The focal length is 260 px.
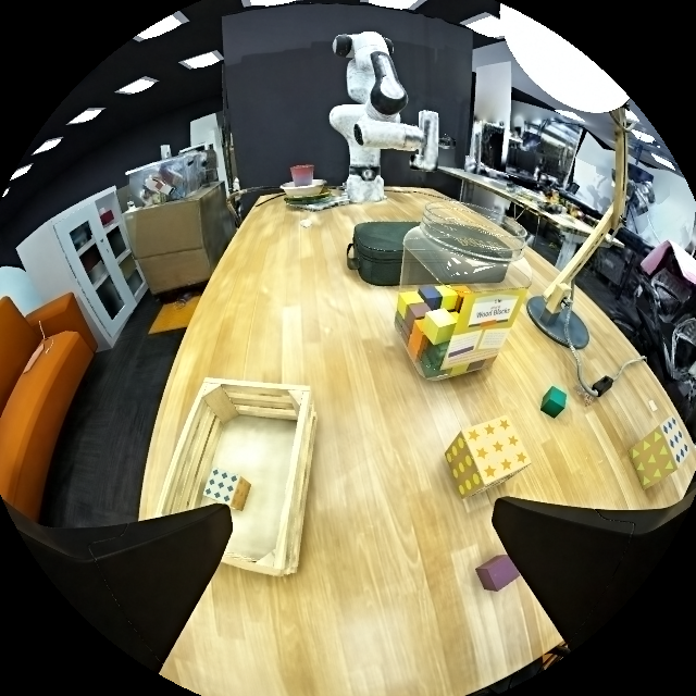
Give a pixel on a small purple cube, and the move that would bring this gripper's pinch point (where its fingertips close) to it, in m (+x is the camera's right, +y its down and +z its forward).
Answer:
(500, 570), offset (0.118, 0.125, 0.063)

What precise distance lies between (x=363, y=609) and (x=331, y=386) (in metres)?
0.239

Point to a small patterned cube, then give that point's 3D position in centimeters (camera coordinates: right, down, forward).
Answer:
(232, 489), at (-9.8, 12.0, 18.3)

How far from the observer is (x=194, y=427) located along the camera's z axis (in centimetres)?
20.2

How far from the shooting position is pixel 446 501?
0.202m

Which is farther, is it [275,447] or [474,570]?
[275,447]

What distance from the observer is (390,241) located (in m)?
0.421

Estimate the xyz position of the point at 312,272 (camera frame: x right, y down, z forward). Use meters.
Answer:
(-0.069, -0.148, 0.491)

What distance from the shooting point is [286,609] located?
133 millimetres

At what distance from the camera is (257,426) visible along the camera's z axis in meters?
0.259

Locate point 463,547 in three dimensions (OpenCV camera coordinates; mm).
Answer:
(104, 178, 168)

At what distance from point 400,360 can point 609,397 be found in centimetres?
36.2

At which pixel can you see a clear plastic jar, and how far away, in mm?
[467, 265], 199 mm

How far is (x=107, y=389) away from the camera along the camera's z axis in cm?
112.5

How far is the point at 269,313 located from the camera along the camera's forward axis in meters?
0.401

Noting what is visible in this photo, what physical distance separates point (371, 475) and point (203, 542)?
201 mm

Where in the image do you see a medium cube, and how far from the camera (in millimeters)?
(480, 455), 181 millimeters

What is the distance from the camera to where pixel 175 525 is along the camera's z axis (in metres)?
0.042

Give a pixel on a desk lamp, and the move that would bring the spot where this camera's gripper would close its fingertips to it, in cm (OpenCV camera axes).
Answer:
(552,308), offset (33.7, -12.2, 27.1)

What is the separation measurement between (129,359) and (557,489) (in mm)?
2023

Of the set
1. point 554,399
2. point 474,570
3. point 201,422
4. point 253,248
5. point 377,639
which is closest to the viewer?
point 377,639

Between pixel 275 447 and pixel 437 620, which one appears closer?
pixel 437 620

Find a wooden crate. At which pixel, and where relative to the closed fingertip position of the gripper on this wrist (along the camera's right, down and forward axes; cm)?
[282, 477], offset (-6.8, 6.8, 15.4)
